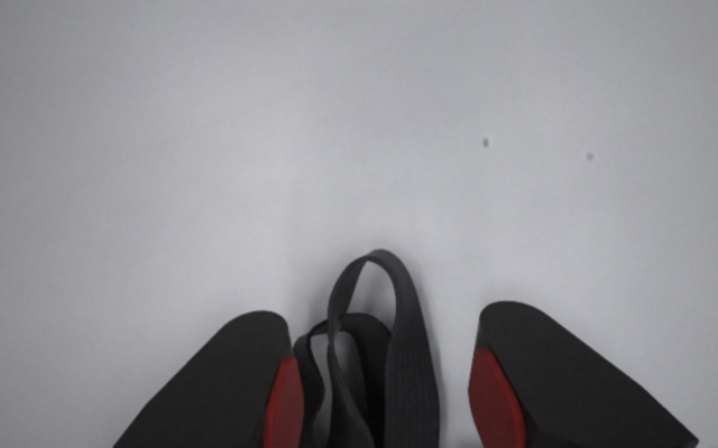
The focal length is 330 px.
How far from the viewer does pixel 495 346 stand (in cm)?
10.3

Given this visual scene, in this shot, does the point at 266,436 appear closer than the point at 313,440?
Yes

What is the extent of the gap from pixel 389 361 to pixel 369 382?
34 millimetres

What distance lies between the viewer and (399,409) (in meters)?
0.141

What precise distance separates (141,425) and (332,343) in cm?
6.4

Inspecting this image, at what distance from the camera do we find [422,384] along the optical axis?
146 millimetres

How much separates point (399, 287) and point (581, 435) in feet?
0.241

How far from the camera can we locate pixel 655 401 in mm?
85

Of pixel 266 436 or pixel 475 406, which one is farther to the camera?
pixel 475 406

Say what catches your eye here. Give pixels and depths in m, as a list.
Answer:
- black backpack (406, 382): 0.143 m

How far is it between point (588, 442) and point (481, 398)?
0.113 feet

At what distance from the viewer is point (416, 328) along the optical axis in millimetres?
150

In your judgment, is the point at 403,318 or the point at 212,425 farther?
the point at 403,318

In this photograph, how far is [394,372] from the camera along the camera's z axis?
0.142 metres

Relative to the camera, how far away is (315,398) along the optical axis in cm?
14.0

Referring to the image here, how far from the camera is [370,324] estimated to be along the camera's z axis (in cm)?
15.0

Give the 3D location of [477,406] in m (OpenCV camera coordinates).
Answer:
(0.041, 0.063, 0.113)

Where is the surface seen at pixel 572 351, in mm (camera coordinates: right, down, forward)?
(65, 39, 100)
